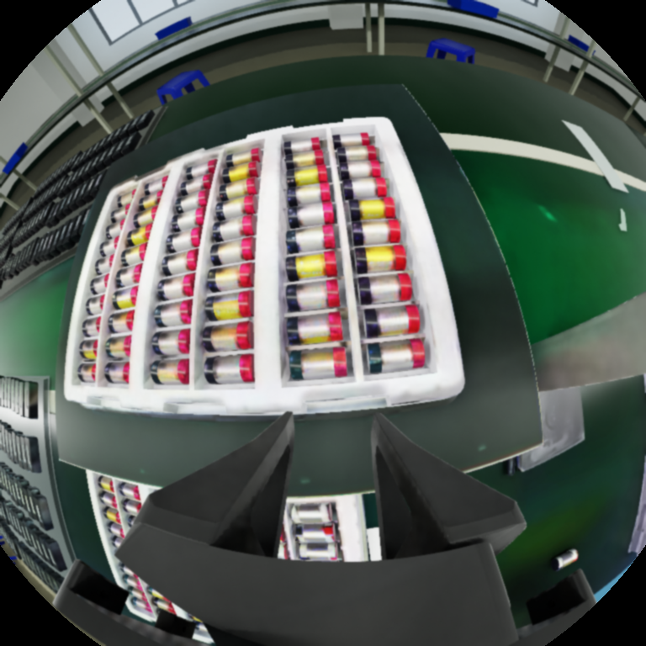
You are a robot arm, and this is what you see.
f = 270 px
From the viewpoint of this photo, the spot at pixel 43,216 is 38.9 cm away.
In camera coordinates, the spot at pixel 290,388 has a depth of 15.3 cm.
Of the pair the spot at pixel 607,316 and the spot at pixel 219,199, the one farther out is the spot at pixel 219,199.
Comparing how far the spot at pixel 186,277 and the spot at pixel 423,153 are from the camera, the farther is the spot at pixel 423,153.
